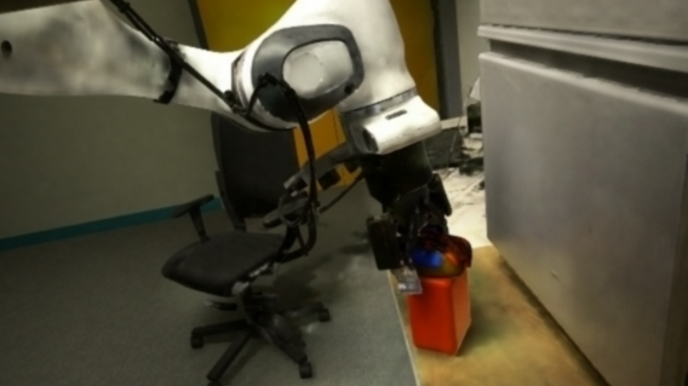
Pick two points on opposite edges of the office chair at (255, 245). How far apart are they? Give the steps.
True size ≈ 64.8 cm
Opposite edges: (162, 265), (316, 233)
Size in pixels = √((316 − 162)² + (265 − 233)²) = 157 px
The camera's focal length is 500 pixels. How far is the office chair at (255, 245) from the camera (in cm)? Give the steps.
Distance from the camera = focal length × true size ÷ size in pixels = 500 × 64.8 ÷ 157 = 206.4 cm
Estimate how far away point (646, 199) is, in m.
0.36
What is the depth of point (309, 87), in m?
0.46
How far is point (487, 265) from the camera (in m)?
0.77
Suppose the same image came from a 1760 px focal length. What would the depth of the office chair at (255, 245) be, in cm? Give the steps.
Distance from the camera = focal length × true size ÷ size in pixels = 1760 × 64.8 ÷ 157 = 726.4 cm
